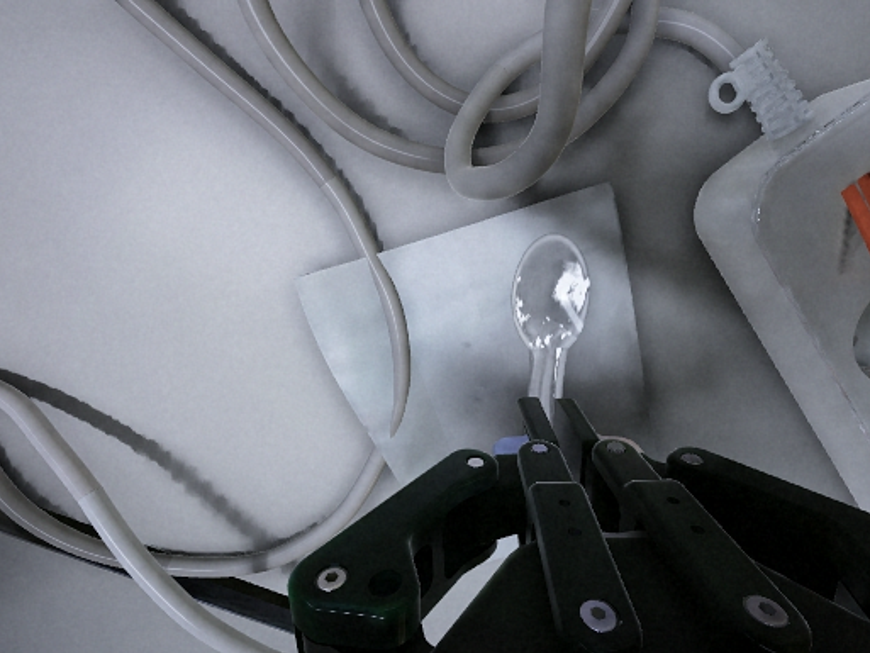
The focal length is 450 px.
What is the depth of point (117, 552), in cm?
16.0
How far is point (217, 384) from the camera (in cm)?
18.6
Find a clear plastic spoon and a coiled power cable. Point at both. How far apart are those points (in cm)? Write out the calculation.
Clear plastic spoon: pixel (558, 290), depth ≈ 15.5 cm
Coiled power cable: pixel (570, 56), depth ≈ 8.3 cm
Difference across the image ≈ 3.8 cm
Depth difference = 15.5 − 8.3 = 7.2 cm
Total distance = √(difference across the image² + depth difference²) = √(3.8² + 7.2²) = 8.1 cm
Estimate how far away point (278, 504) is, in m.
0.202
